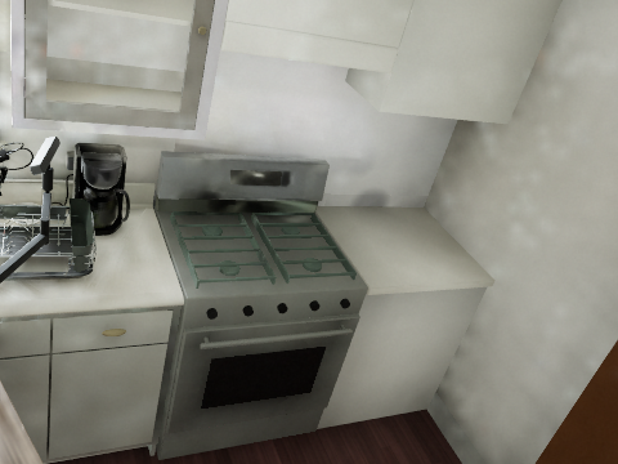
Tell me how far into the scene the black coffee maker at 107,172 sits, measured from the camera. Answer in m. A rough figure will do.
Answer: 2.2
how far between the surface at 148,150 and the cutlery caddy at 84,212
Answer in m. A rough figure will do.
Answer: 0.4
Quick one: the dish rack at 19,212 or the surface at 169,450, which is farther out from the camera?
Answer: surface at 169,450
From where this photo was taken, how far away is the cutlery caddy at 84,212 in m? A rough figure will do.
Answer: 2.2
